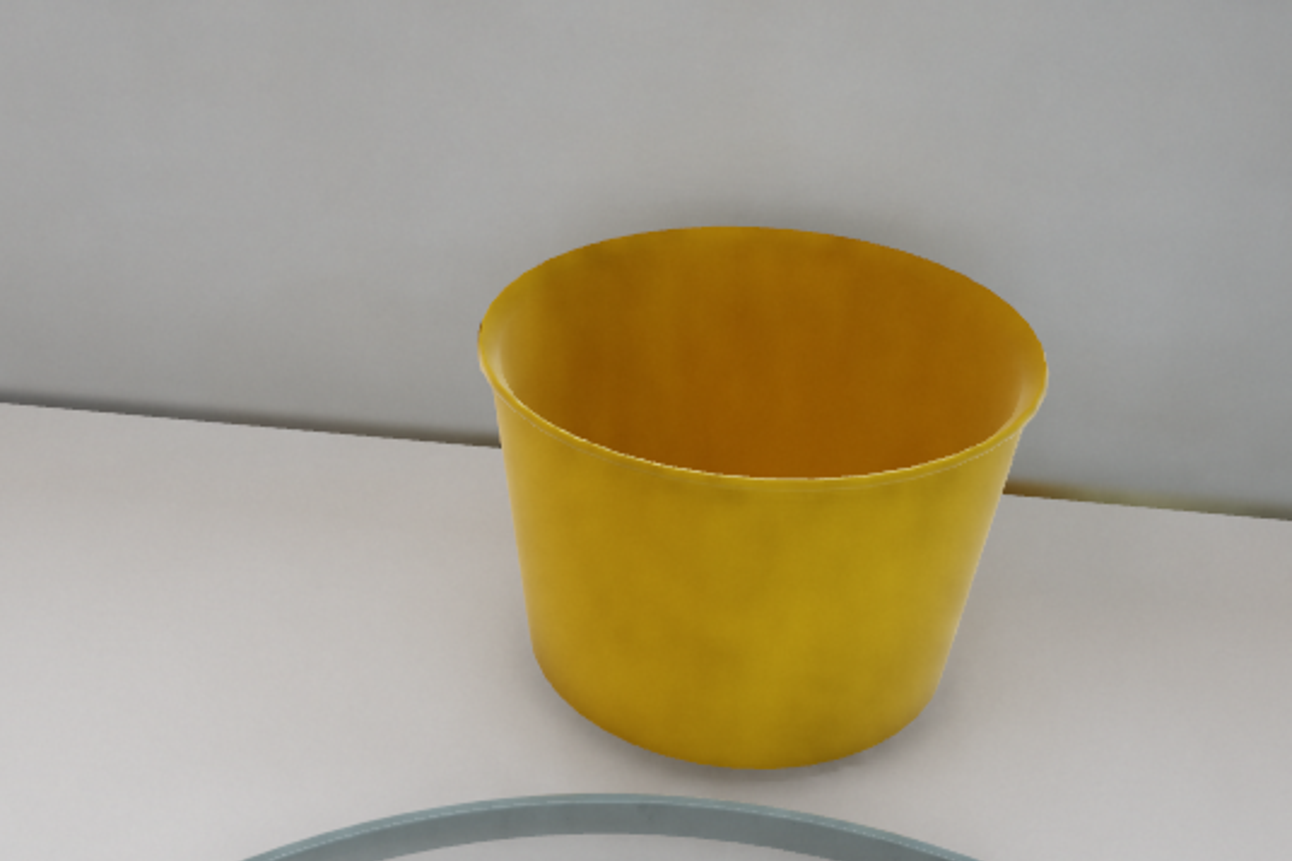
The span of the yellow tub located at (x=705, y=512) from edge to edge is 4.6 inches.
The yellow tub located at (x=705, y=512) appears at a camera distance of 13.2 inches.
